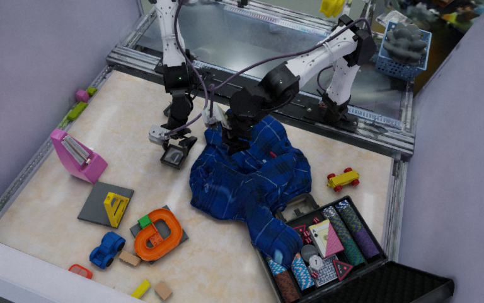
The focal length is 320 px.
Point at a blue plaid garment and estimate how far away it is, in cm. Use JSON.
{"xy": [278, 172], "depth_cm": 97.6}
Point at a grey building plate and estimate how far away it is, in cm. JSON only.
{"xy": [99, 216], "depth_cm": 95.7}
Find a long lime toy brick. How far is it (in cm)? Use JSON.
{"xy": [74, 112], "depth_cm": 115.1}
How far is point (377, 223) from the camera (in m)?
0.997
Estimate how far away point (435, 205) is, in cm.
87.1
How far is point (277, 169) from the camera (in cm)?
98.0
